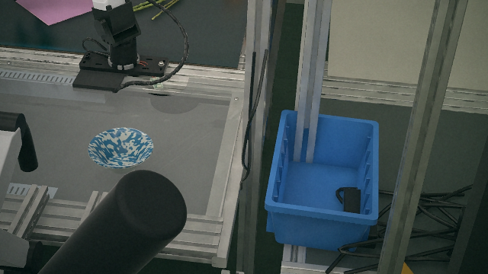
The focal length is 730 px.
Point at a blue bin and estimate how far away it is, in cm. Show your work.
Position in the image: (312, 222)
Opposite edges: (269, 175), (378, 188)
Size in the image = √((378 - 269)² + (188 - 175)²) = 110 px
Real size ≈ 18.5 cm
Distance = focal length × real size / size in the image = 730 × 18.5 / 110 = 122.8 cm
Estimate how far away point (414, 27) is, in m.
1.914
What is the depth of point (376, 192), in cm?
123.0
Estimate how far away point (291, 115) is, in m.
1.401
